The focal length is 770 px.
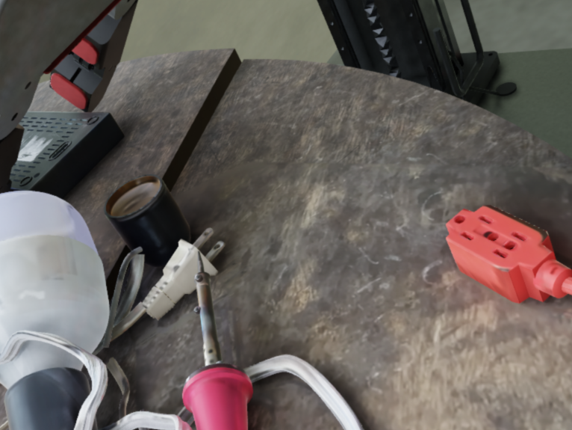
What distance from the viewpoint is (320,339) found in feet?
1.25

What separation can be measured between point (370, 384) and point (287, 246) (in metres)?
0.12

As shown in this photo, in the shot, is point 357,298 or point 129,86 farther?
point 129,86

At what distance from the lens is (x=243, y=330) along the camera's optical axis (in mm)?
410

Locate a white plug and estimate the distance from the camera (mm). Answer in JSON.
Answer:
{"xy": [174, 271], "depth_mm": 438}

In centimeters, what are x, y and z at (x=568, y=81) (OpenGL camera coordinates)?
(37.4, 17.7, -101.5)

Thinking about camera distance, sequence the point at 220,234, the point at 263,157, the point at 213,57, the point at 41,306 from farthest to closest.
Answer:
1. the point at 213,57
2. the point at 263,157
3. the point at 220,234
4. the point at 41,306

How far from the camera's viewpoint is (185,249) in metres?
0.44

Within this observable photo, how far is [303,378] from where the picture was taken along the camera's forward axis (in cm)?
35.8

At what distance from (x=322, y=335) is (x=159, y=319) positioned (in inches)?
4.29

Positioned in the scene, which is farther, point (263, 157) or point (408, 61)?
point (408, 61)

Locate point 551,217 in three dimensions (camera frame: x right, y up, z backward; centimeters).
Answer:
(13.2, -0.1, -38.3)

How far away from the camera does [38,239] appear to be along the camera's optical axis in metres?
0.39

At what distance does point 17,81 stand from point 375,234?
21.0 centimetres

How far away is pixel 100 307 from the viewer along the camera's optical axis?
403 mm

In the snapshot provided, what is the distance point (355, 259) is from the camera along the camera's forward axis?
0.42 meters

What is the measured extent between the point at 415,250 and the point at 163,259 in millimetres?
160

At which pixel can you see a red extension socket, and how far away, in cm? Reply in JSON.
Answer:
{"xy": [527, 256], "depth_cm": 33.9}

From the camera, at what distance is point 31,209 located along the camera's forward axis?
1.338 ft
